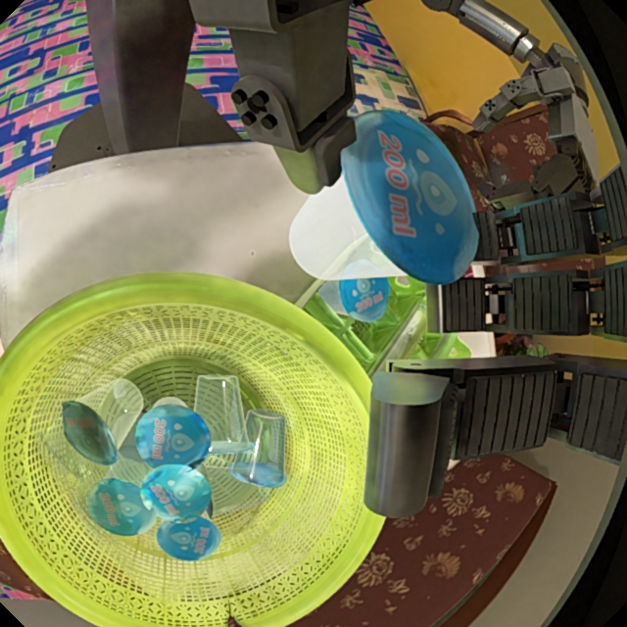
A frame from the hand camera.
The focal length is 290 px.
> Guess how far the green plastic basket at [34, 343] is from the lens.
116 mm.
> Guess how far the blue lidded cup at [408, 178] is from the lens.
91 mm.
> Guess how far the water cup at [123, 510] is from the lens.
196 mm.
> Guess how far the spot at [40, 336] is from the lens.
119 mm.
